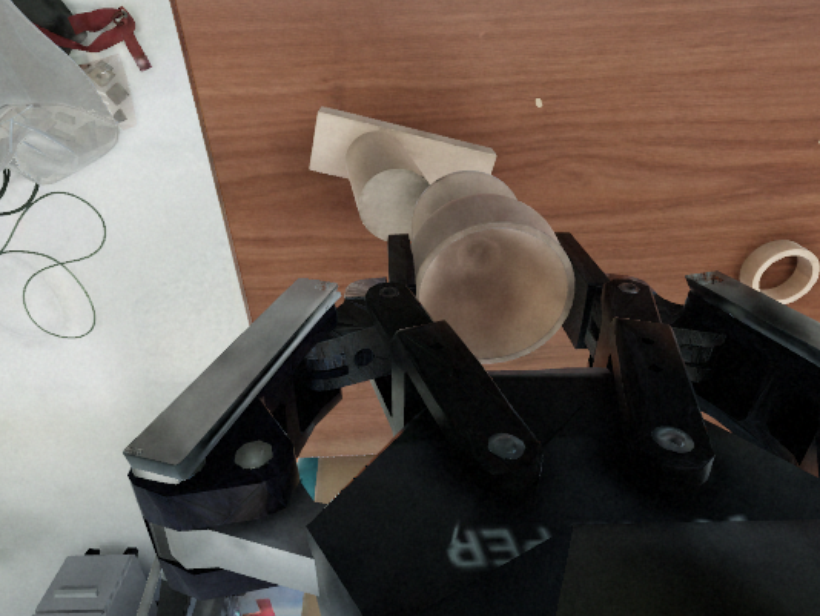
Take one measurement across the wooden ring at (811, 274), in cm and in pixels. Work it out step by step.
True size ≈ 4.3 cm
Opposite edges: (750, 253), (812, 285)
Apparent size = √((812 - 750)² + (285 - 253)²) = 70 px
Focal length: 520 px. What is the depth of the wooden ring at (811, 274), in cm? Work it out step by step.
Distance from the camera = focal length · true size / apparent size = 520 · 4.3 / 70 = 31.9 cm
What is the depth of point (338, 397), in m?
0.127
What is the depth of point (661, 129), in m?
0.295
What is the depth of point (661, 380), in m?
0.090
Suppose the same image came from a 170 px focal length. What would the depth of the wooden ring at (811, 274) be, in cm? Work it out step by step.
Distance from the camera = focal length · true size / apparent size = 170 · 4.3 / 70 = 10.4 cm
